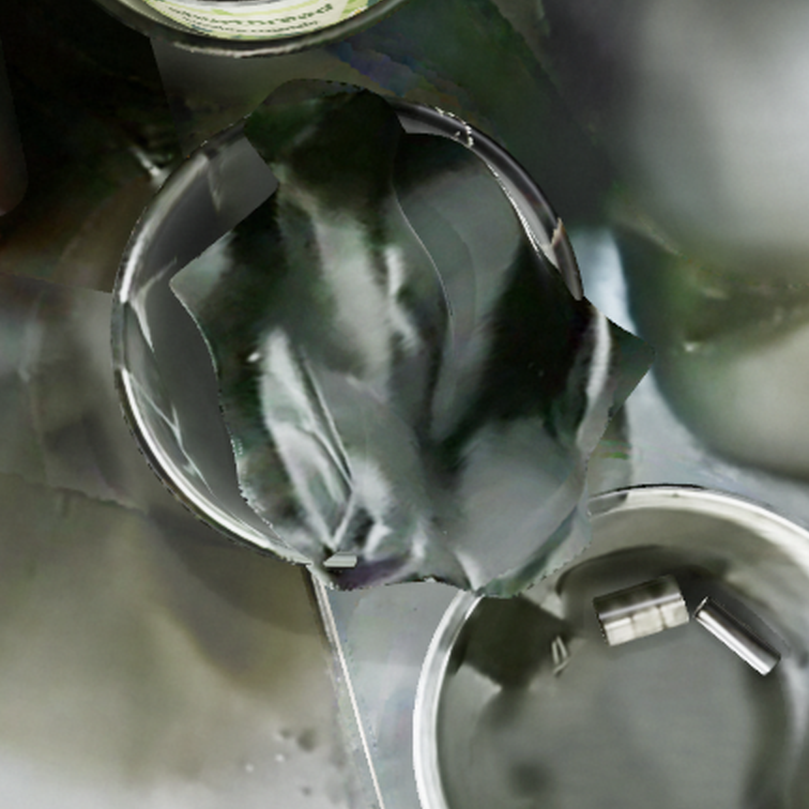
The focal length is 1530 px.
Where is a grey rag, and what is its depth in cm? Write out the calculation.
Location: (380, 288)
Opposite edges: (255, 208), (571, 561)
Size in pixels = √((571 - 255)² + (561 - 208)²) = 474 px
Real size ≈ 20.3 cm
Depth = focal length · real size / size in pixels = 1530 · 20.3 / 474 = 65.5 cm
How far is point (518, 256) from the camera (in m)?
0.647
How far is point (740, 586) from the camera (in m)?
0.716
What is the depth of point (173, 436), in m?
0.706
